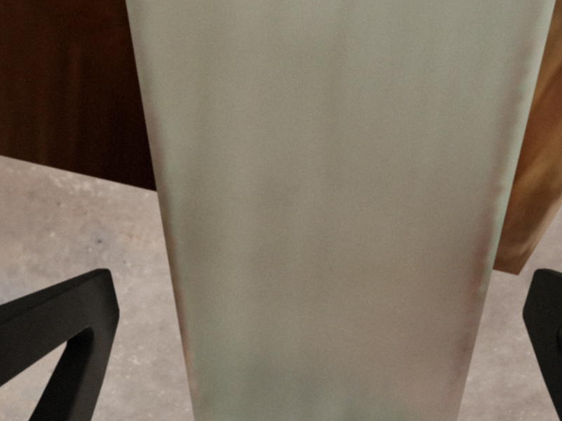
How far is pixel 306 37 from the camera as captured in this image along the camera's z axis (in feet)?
0.256

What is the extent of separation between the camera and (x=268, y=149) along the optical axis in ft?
0.284

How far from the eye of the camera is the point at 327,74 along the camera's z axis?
80mm

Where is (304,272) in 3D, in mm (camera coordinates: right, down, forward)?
(5, 13, 98)

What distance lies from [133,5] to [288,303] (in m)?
0.062

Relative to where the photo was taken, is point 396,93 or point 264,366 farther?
point 264,366

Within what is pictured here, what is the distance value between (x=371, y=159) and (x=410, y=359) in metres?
0.049

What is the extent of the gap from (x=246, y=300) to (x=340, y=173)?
0.113 feet

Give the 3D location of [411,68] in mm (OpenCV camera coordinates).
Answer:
(21, -23, 79)

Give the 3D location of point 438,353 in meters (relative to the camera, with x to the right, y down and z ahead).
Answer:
(0.035, 0.032, 0.105)

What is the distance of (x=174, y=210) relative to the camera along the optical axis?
9.3cm

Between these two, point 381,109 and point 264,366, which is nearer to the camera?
point 381,109

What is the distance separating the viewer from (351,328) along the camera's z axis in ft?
0.340

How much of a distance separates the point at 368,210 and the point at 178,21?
0.046 m

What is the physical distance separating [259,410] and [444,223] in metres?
0.065

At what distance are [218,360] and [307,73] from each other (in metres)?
0.067

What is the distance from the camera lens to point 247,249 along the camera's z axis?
9.6 centimetres

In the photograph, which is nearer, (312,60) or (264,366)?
(312,60)

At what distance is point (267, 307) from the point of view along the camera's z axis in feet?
0.334

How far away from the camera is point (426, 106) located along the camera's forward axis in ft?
0.268

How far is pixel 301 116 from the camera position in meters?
0.084
